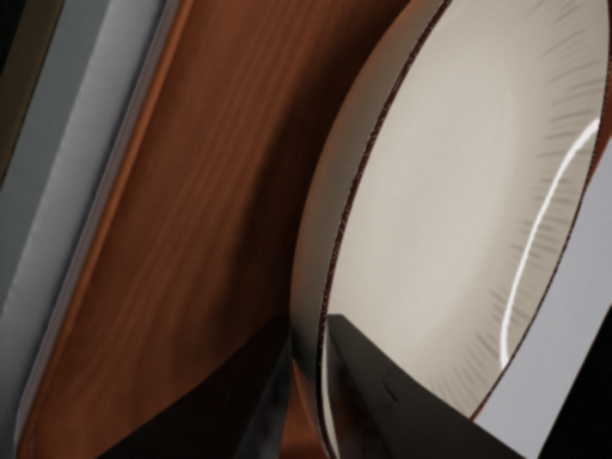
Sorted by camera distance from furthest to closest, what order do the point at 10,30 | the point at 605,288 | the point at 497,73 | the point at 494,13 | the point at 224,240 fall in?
the point at 10,30
the point at 605,288
the point at 497,73
the point at 494,13
the point at 224,240

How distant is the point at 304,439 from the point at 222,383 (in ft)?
0.426

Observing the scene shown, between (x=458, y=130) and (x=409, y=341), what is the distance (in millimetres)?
79

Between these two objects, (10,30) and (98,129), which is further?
(10,30)

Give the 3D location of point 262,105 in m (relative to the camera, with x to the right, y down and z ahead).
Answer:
(-0.011, -0.031, 0.155)

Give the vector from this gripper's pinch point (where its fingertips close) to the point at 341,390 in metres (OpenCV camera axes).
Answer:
(0.005, 0.009, -0.030)

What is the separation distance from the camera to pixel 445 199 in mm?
215

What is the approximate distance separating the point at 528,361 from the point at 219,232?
1.028 feet

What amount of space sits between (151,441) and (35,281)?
60mm

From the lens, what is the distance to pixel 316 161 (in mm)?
177

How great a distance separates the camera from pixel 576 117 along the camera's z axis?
0.246m

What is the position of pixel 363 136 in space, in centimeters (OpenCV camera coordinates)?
(1.2, -1.9, 12.4)

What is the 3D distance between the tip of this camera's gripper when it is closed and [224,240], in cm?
3.3

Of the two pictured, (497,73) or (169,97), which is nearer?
(169,97)

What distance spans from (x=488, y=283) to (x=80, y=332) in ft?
0.576

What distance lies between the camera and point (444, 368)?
243mm

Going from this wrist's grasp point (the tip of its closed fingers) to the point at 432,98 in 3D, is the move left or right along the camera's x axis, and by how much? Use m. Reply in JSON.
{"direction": "right", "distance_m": 0.036}

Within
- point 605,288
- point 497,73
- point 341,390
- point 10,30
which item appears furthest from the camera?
point 10,30

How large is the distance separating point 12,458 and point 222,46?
0.361 feet

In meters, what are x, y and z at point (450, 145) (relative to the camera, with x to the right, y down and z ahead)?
(0.048, -0.028, 0.204)

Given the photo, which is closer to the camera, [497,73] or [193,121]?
[193,121]

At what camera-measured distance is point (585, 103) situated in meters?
0.242

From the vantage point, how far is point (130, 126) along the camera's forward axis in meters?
0.123

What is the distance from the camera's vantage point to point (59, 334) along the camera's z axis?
0.125 metres

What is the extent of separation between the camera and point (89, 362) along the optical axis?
0.480 feet

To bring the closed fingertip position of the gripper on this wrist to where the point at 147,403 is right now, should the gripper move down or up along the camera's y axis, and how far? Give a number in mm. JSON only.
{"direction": "down", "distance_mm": 23}

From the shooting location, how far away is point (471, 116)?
0.684 feet
